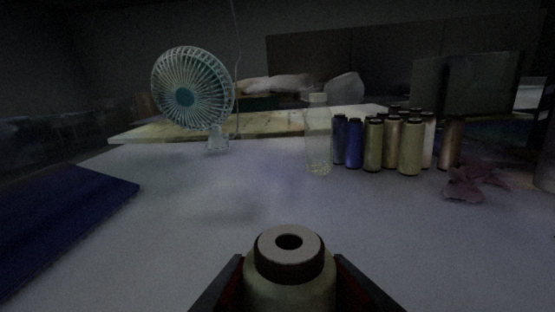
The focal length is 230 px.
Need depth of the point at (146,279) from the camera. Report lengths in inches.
11.2

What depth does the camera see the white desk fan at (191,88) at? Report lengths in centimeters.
58.6

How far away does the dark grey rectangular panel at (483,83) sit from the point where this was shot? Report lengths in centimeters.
83.6

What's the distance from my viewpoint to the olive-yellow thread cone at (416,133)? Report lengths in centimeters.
46.5

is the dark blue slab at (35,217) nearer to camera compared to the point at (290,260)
nope

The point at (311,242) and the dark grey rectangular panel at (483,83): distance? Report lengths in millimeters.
1097

